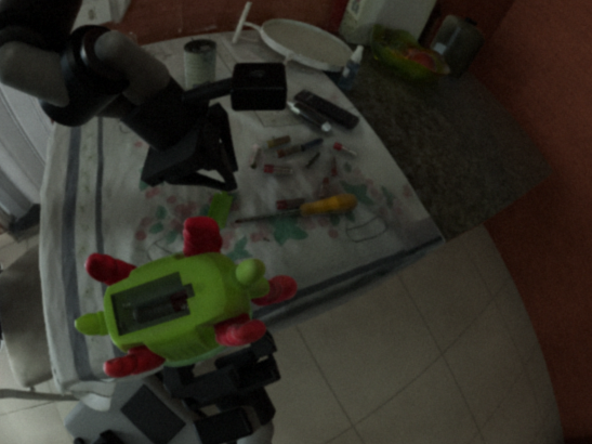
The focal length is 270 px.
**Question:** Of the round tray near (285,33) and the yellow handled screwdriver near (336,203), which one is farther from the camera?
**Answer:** Given the yellow handled screwdriver near (336,203) and the round tray near (285,33), the farther one from the lens is the round tray.

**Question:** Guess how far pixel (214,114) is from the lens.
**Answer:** The range from the camera to pixel (214,114) is 23.3 centimeters.

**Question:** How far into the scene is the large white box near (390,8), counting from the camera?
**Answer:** Looking through the camera, the large white box near (390,8) is about 69.5 centimeters away.

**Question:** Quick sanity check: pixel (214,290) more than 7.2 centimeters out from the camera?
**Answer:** Yes

